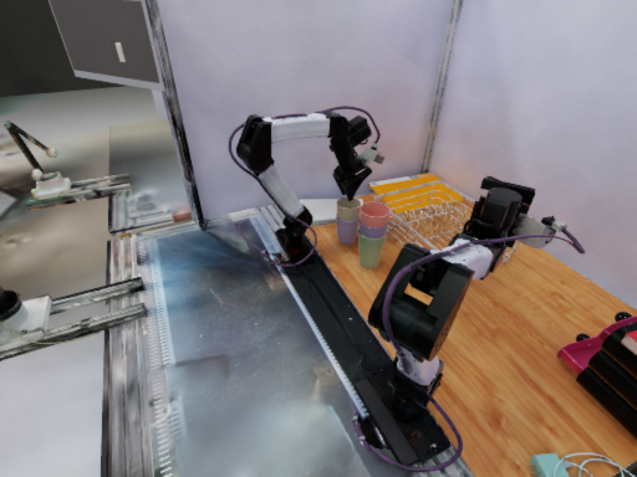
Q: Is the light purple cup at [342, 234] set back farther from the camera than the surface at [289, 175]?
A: no
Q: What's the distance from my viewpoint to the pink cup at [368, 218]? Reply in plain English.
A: The camera is 991 millimetres from the pink cup at [368, 218].
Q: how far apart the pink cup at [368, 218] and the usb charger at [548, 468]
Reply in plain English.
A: The distance is about 649 millimetres.
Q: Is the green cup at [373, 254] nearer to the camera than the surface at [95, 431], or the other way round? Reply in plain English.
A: Pretty sure it's the green cup at [373, 254].
